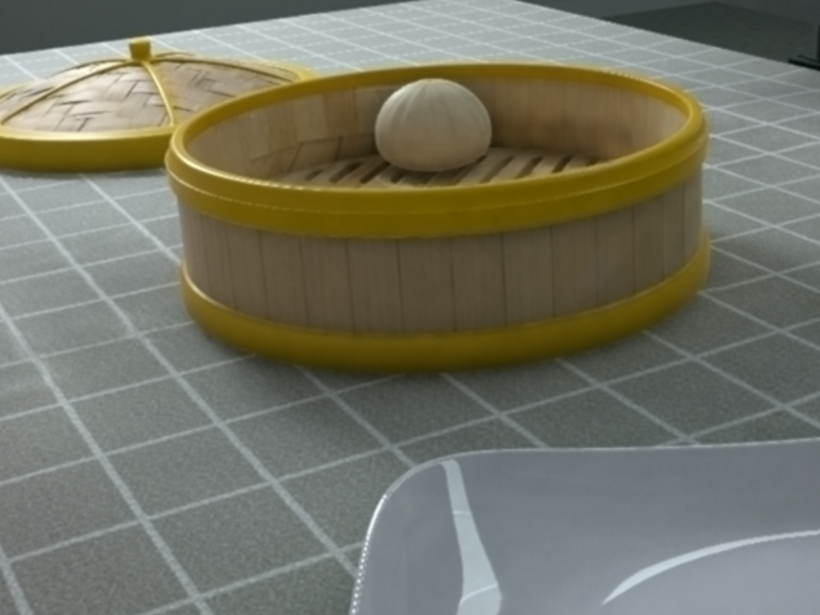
Query: How wide is the white steamed bun at pixel column 436, row 130 from the gripper's point of view?
Result: Roughly 5.2 cm.
